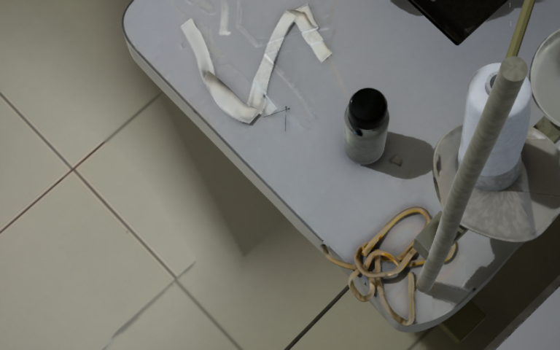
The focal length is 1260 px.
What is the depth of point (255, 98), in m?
1.371
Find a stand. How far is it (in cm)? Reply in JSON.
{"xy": [519, 208], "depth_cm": 118.9}
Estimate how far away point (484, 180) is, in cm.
118.2
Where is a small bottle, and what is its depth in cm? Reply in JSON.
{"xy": [365, 154], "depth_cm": 130.9}
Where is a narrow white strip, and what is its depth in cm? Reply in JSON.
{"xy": [253, 107], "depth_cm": 136.8}
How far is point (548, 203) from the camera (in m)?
1.189
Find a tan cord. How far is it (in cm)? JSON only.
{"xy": [367, 246], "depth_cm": 130.7}
